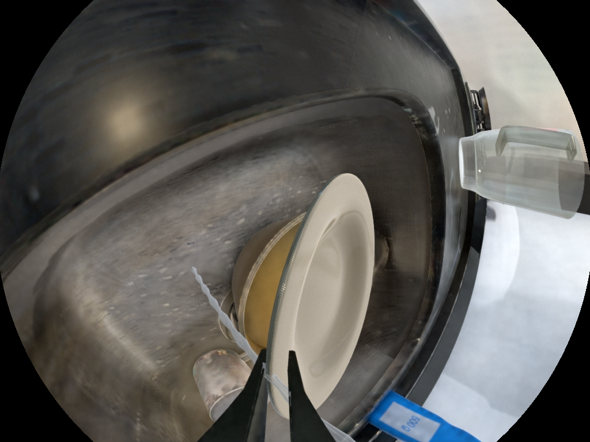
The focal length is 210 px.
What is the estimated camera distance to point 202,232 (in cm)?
20.7

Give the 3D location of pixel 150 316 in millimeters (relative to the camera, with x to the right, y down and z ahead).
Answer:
(-161, 107, 173)

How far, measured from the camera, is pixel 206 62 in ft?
0.12

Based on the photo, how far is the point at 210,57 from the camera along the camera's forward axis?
3.5 cm

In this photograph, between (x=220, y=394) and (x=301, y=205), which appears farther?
(x=301, y=205)

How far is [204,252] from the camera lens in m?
0.21

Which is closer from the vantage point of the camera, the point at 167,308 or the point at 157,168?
the point at 157,168

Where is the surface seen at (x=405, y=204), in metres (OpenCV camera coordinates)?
(0.145, -0.022, 0.244)

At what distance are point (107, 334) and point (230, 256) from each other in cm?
18.3

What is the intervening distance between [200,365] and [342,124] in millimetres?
337

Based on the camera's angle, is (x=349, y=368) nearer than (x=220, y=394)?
No

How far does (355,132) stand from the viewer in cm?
21.6

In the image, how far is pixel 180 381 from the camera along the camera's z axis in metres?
0.19

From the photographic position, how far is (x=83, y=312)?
0.378 feet

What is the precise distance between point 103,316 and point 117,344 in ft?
0.13

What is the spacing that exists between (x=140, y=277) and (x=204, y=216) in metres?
0.10

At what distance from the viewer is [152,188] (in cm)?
15.2
